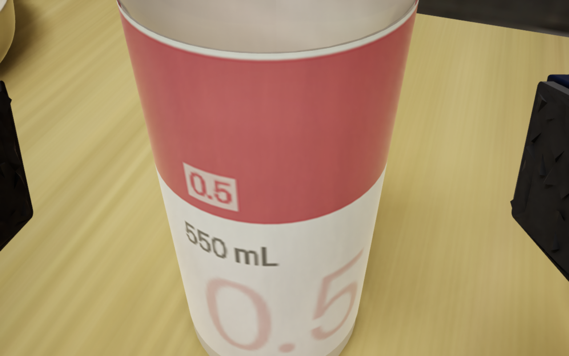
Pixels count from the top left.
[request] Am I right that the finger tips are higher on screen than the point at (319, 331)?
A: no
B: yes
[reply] B
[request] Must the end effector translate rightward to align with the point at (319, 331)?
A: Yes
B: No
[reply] A
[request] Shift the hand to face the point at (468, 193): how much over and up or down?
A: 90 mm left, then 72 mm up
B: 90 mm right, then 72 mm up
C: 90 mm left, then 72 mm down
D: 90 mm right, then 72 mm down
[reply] D
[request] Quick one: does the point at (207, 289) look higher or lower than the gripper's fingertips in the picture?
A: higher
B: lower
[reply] B
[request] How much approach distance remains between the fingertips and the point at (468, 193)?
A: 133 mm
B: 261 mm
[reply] A
